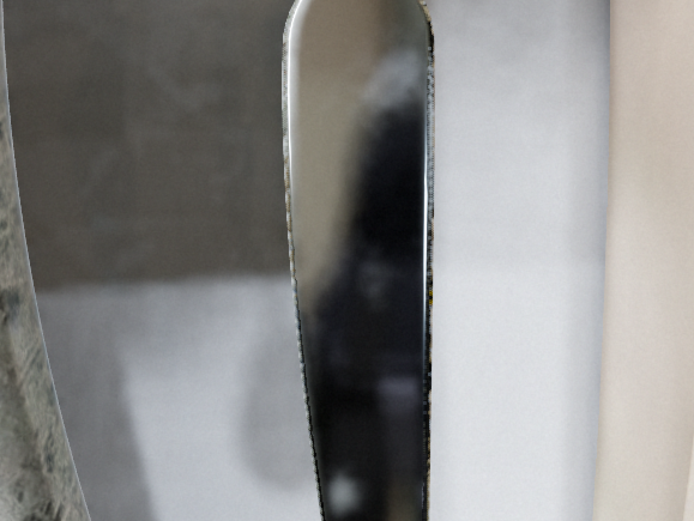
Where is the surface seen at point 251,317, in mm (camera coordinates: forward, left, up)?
(273, 35, -20)

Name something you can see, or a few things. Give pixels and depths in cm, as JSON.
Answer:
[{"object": "spoon", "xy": [364, 192], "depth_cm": 6.8}]

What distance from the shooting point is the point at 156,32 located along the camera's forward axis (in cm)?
24.6

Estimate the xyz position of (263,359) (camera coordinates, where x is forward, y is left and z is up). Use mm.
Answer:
(277, 31, -36)

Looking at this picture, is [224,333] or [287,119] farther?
[224,333]

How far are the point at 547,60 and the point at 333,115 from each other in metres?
0.193

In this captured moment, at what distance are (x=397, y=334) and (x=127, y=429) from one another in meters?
0.244

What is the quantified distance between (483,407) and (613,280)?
6.9 centimetres

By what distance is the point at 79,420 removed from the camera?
29.0cm

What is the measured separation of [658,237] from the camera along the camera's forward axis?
19.9 centimetres

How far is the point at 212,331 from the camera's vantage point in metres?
0.275

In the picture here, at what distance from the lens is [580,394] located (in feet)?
0.899

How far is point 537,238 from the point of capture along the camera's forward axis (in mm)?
258

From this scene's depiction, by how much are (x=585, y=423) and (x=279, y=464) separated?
12.0 cm

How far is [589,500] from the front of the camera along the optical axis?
0.944 feet

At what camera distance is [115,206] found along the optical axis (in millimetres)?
264
